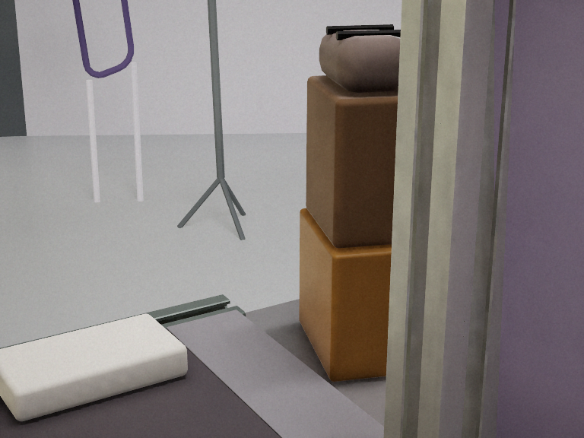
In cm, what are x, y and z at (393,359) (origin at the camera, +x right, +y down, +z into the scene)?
(3.5, 4.8, 33.1)

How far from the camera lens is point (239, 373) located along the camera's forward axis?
17.84 inches

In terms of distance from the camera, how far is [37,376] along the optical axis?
0.418 metres

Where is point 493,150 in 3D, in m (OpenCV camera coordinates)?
(0.063, -0.021, 0.302)

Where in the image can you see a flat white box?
(45, 376)

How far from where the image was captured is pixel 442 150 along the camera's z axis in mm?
289

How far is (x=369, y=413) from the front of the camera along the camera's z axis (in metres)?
0.431

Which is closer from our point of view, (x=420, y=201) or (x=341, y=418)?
(x=420, y=201)

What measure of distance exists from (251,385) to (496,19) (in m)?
0.221

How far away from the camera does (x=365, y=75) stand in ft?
1.376

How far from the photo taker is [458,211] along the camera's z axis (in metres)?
0.292

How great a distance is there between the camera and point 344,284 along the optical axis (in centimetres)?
43.9

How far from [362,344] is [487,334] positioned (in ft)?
0.462

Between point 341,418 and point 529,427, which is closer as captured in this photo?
point 529,427

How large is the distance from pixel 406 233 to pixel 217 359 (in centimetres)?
18.3

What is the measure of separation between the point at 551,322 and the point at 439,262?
0.039 metres

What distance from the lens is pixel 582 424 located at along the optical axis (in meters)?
0.297

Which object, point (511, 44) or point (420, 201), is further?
point (420, 201)
